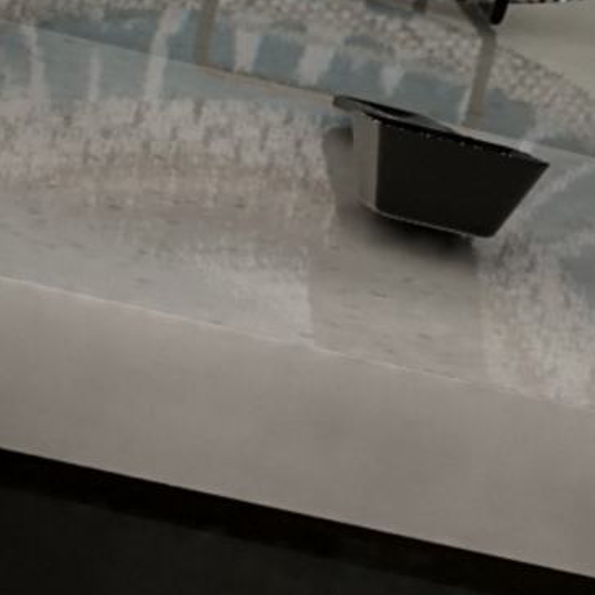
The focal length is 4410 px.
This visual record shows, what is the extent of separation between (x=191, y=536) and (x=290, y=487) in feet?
0.094

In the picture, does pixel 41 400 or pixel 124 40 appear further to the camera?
pixel 124 40

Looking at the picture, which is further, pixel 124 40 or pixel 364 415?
pixel 124 40

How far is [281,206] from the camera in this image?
1.054m

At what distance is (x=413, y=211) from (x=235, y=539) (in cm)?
12.0

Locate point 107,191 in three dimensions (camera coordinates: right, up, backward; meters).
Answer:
(-0.044, 0.025, -1.021)

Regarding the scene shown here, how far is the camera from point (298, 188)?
107.8 cm

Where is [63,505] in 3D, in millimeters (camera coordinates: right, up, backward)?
(-51, -45, -951)

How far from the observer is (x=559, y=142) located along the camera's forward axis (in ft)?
4.007

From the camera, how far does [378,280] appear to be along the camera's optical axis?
1006 mm

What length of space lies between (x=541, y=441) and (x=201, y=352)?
76 millimetres

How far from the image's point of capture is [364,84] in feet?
4.030

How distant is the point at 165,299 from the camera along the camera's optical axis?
3.076 feet

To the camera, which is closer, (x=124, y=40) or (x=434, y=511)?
(x=434, y=511)

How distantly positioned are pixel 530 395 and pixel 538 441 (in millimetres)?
10

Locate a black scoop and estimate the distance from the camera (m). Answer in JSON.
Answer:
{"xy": [396, 178], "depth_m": 1.036}

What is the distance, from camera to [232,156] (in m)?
1.093

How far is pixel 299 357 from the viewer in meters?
0.933
